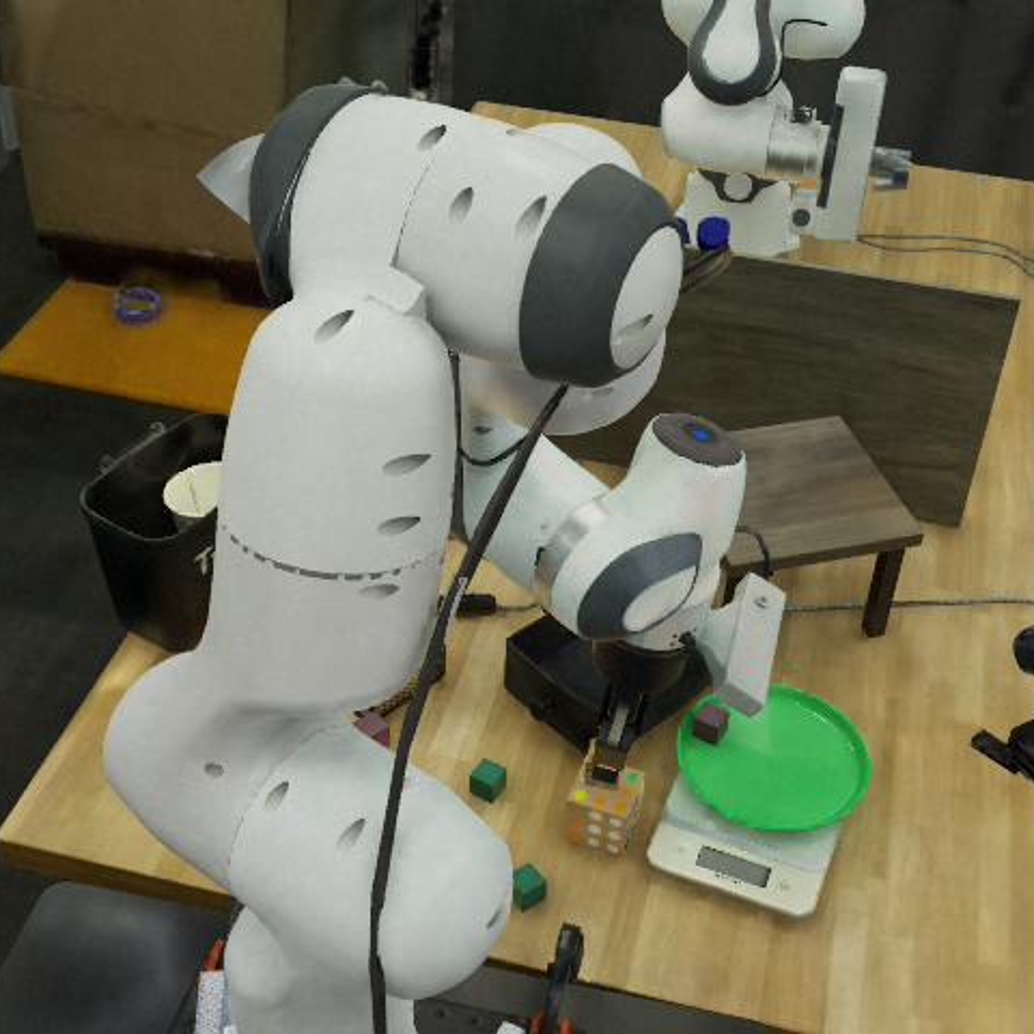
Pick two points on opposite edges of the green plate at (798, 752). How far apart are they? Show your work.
True size ≈ 17.6 cm
Opposite edges: (678, 757), (870, 757)
Size in pixels = 870 - 678 = 192 px
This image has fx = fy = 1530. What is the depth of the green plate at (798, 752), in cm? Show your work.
Distance from the camera = focal length × true size / size in pixels = 1530 × 17.6 / 192 = 140.3 cm
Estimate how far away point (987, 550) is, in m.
1.690
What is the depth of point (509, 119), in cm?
245.0
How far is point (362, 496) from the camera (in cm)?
67.3
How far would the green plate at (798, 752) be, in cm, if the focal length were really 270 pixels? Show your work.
Distance from the camera = focal length × true size / size in pixels = 270 × 17.6 / 192 = 24.8 cm
